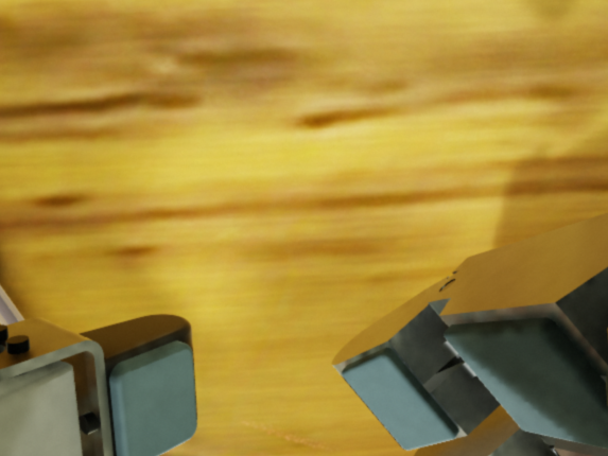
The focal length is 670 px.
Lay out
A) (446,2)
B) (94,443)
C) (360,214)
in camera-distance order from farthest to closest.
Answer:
(360,214) → (446,2) → (94,443)

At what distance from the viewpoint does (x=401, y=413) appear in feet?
0.450

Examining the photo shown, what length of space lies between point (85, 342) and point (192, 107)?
13.5cm

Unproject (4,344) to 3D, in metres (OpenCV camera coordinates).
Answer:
(-0.054, 0.021, 0.119)

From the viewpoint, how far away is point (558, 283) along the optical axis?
90 millimetres

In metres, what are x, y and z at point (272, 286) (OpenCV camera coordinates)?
(-0.013, 0.023, 0.264)

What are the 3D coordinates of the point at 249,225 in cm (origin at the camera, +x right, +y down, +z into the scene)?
(-2.1, -0.1, 25.5)

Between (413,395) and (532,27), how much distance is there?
16.2cm

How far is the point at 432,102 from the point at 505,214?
0.177ft

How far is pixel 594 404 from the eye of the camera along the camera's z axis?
8.9 cm

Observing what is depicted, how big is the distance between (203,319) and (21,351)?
152 millimetres

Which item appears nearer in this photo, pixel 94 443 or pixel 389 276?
pixel 94 443

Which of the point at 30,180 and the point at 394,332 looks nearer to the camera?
the point at 394,332

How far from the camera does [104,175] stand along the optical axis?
24.4cm

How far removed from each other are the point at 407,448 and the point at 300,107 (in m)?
0.137

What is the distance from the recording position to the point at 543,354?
91 mm

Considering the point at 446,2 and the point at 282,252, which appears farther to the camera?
the point at 282,252

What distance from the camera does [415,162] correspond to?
9.96 inches

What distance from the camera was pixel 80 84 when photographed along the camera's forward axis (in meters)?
0.233

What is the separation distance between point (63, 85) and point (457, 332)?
0.582ft

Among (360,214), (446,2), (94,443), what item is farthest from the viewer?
(360,214)

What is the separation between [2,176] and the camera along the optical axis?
24.1 centimetres

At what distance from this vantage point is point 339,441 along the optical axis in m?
0.290
